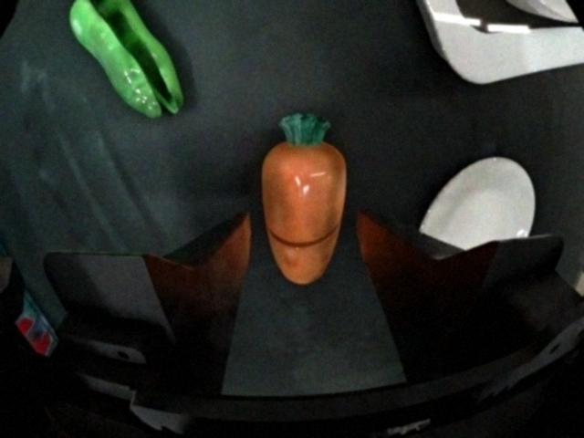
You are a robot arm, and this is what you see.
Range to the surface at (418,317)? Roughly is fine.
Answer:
0.07 meters.
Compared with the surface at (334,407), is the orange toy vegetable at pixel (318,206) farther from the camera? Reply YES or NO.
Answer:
YES.
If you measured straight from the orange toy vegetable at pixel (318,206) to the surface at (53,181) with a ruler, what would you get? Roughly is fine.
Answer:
0.16 meters.
